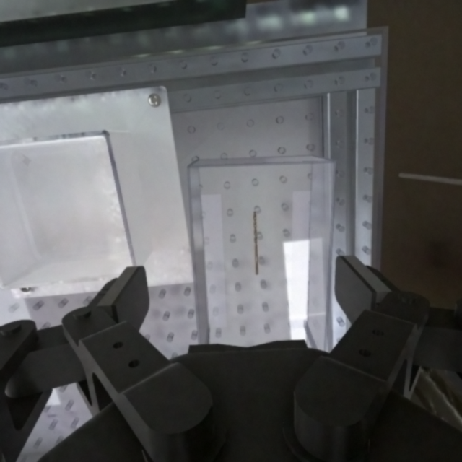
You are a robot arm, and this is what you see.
Quick one: in the hand's frame, is the surface at x=119, y=16 up or down from the tool line, and how far in mm?
=> up 147 millimetres
Gripper aimed at the clear container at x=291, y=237, within 24 millimetres? Answer yes or no.
=> no
Next target the surface at x=154, y=115: what gripper-frame move gets the fingertips there in mm?
=> left 66 millimetres, up 79 millimetres, forward 138 millimetres
What lateral and vertical jog brings the TCP onto the line toward the surface at x=151, y=136 in mm?
=> left 69 millimetres, up 62 millimetres
What is the forward (approach-axis) distance from the jaw tips to the clear container in mm?
=> about 138 millimetres
How far across, left or right, is the surface at x=119, y=16 from the jaws in mm?
=> left 87 millimetres
Tell me the distance from the viewpoint to the surface at x=151, y=136. [mm]
=> about 265 millimetres
Distance the end effector must still advance to come level with the surface at x=119, y=16 in mm?
=> about 135 millimetres
